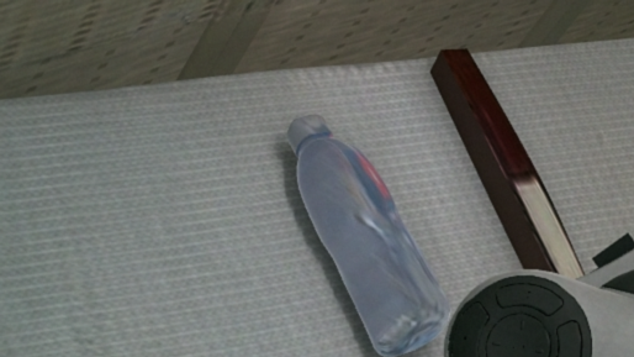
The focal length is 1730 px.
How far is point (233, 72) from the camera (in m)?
1.473
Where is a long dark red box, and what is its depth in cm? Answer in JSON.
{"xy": [492, 159], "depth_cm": 132.0}
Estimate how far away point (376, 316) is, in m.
1.186
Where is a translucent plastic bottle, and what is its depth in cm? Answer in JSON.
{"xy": [333, 187], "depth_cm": 120.8}
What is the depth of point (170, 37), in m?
1.344
